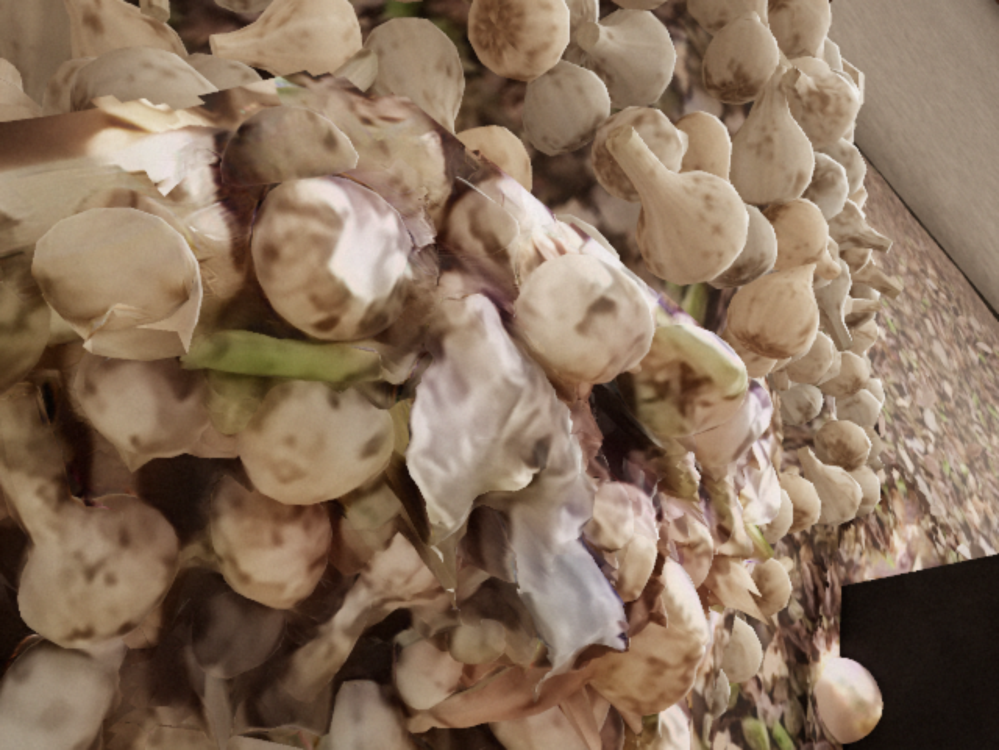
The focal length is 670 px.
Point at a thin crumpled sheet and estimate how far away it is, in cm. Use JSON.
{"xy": [501, 449], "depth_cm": 16.4}
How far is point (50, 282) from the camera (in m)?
0.136
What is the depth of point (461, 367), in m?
0.175
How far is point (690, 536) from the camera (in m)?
0.272
